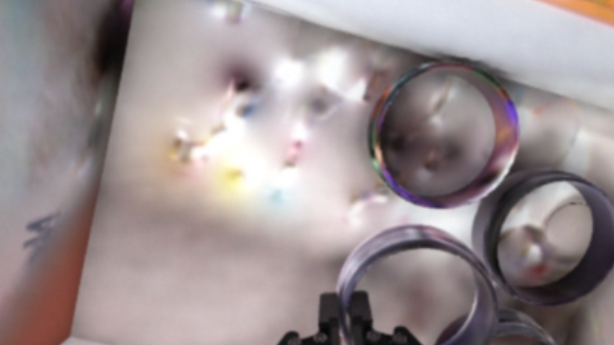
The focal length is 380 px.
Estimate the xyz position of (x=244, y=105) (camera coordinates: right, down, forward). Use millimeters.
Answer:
(-31, -35, 202)

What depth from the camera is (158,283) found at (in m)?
0.216

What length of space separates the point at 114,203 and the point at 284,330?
0.384ft

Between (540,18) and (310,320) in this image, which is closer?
(540,18)

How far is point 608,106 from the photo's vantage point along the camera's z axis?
186 millimetres

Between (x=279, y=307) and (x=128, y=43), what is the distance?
161 millimetres

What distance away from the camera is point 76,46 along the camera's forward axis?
165 millimetres

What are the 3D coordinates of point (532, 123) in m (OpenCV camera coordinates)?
(0.122, -0.026, 0.194)

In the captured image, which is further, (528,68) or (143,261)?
(143,261)

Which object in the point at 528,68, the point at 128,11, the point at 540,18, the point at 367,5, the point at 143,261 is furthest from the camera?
the point at 143,261

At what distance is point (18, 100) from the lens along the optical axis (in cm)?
14.4

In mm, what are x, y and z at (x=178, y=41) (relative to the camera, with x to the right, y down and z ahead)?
(-64, -66, 199)

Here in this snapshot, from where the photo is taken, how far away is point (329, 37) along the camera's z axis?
0.637 ft

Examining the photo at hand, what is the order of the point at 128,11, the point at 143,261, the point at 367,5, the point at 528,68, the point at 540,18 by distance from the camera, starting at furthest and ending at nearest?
the point at 143,261 → the point at 128,11 → the point at 528,68 → the point at 367,5 → the point at 540,18

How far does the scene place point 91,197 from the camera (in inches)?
8.14

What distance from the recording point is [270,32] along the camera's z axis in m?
0.196

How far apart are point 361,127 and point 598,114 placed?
0.420 ft

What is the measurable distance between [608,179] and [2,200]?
283 mm

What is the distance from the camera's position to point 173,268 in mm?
215

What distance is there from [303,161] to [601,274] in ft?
0.556

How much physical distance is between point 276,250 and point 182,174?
6.5 cm

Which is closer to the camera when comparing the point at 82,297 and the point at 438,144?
the point at 438,144

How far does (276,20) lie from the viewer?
0.195 metres
